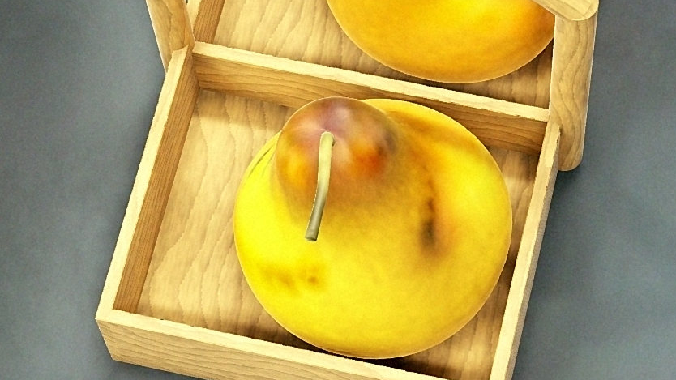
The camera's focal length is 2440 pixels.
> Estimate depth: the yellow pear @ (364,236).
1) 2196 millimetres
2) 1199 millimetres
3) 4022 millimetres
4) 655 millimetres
4
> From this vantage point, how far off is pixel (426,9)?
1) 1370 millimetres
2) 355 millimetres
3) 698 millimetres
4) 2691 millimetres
3
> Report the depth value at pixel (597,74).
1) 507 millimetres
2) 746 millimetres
2
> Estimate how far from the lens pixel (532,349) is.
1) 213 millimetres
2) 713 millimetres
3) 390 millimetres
2
